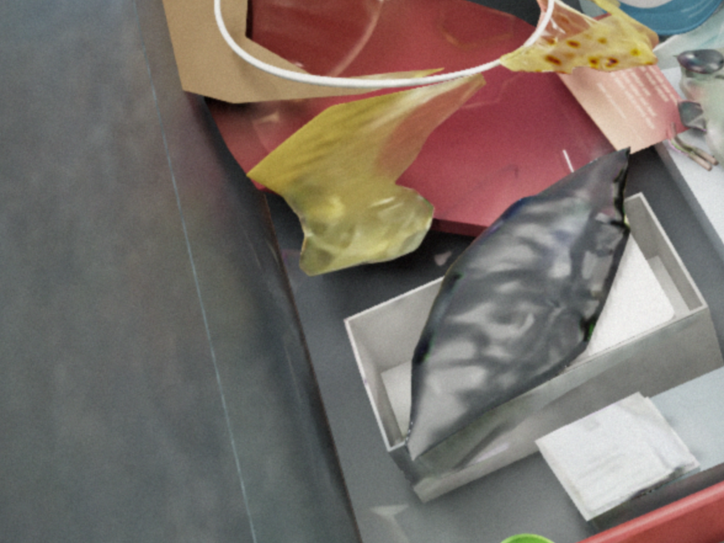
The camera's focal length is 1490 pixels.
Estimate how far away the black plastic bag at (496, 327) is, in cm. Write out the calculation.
Real size: about 17.8 cm
Opposite edges: (410, 414), (624, 200)
Size in pixels = sqrt((624 - 410)^2 + (414 - 200)^2) = 303 px
Distance = focal length * real size / size in pixels = 1490 * 17.8 / 303 = 87.5 cm
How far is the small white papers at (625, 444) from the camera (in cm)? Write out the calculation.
Real size: about 6.3 cm
Opposite edges: (561, 477), (667, 424)
Size in pixels = sqrt((667 - 561)^2 + (477 - 424)^2) = 119 px
Distance = focal length * real size / size in pixels = 1490 * 6.3 / 119 = 78.9 cm
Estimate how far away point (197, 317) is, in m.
0.728
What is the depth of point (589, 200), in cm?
87.6
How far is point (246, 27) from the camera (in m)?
0.983
